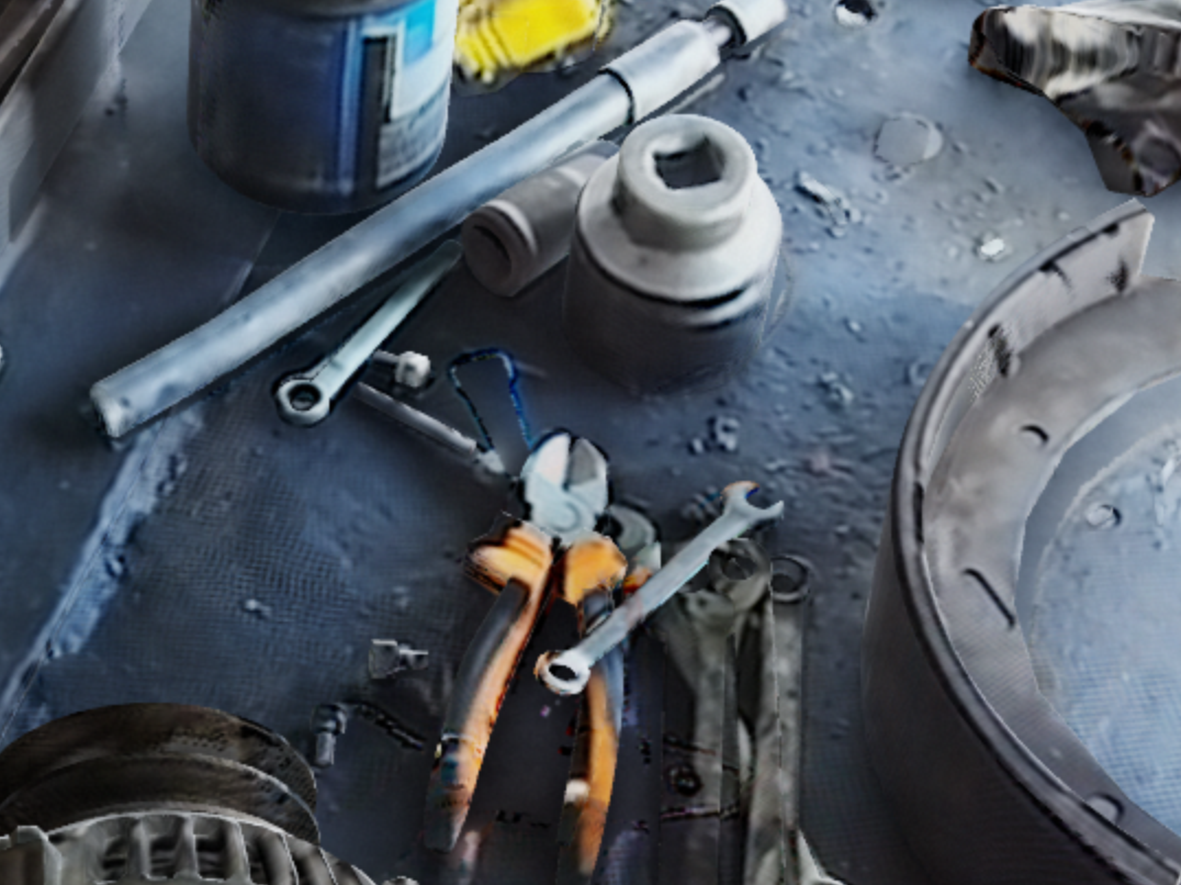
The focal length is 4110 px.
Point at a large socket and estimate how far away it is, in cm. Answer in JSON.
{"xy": [646, 304], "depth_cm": 126.7}
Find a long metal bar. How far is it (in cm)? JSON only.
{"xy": [143, 391], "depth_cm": 124.8}
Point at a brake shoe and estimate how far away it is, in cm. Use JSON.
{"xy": [953, 594], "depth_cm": 120.2}
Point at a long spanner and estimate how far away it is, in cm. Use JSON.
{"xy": [683, 635], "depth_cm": 122.6}
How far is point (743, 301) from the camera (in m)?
1.274
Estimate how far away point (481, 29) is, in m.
1.364
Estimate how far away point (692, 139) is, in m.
1.270
